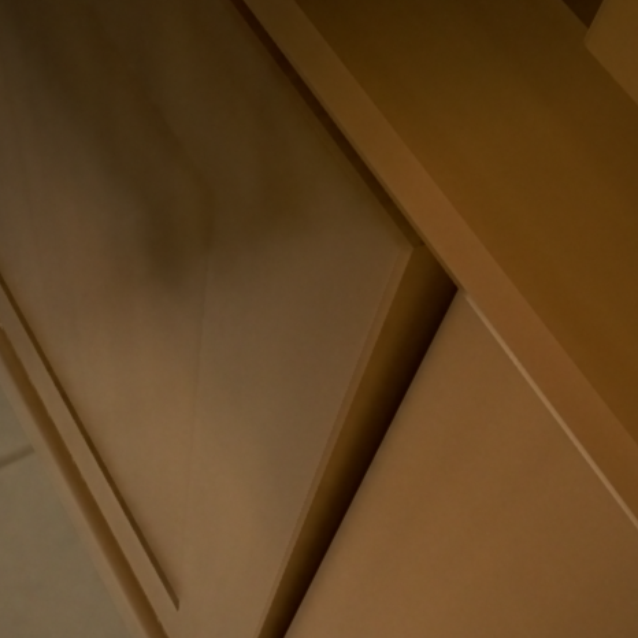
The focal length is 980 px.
How far back from the lens is the spot at (474, 553)?
[A] 0.157m
[B] 0.091m
[C] 0.053m
Answer:
A
From where this photo was taken, how far away is the spot at (388, 367)?
[A] 0.054m
[B] 0.152m
[C] 0.091m
Answer:
B
I need the actual distance from the spot at (271, 45) to the spot at (474, 553), not the on-screen one.
[A] 0.085m
[B] 0.048m
Answer:
A
quick q: the spot at (533, 25) farther from cam than the spot at (404, 496)?
[A] No
[B] Yes
Answer:
A
Is the spot at (226, 223) further away from the camera than the spot at (6, 494)?
[A] Yes
[B] No
Answer:
B
